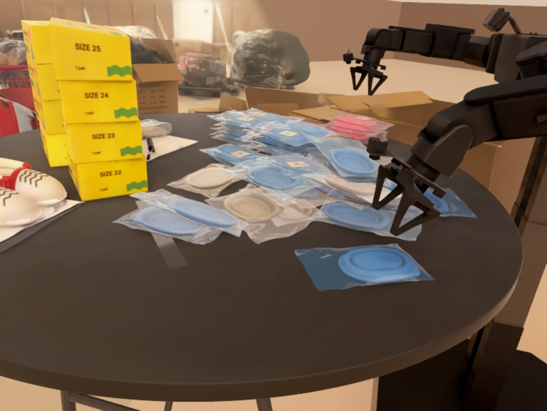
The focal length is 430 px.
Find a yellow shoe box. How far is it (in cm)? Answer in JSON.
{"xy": [112, 98], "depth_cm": 86.6}
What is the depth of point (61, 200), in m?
0.895
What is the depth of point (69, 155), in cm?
100.4
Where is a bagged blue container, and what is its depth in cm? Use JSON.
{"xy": [349, 265], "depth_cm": 72.4}
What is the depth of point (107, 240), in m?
0.780
